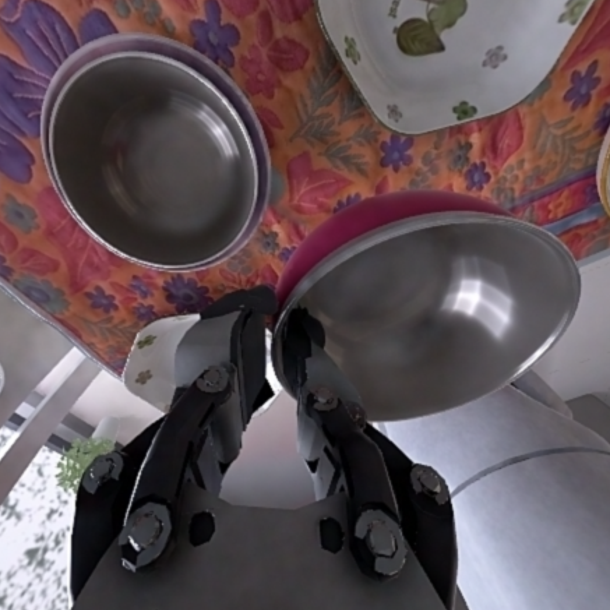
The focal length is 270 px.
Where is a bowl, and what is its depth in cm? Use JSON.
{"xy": [137, 168], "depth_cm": 21.0}
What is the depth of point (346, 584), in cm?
4.8
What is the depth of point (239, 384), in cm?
8.9
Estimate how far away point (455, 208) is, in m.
0.087
